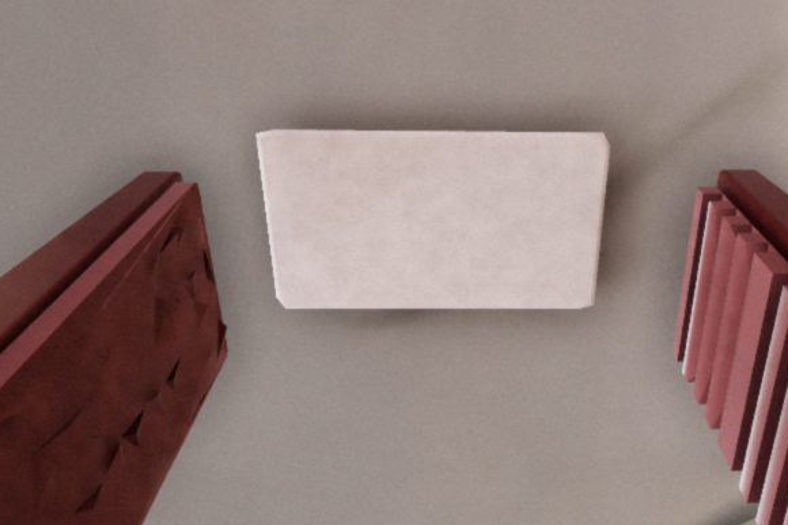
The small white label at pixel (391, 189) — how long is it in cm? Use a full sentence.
The object referred to as the small white label at pixel (391, 189) is roughly 4.2 centimeters long.
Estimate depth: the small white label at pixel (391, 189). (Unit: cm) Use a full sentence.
The image puts the small white label at pixel (391, 189) at a depth of 8.9 centimeters.
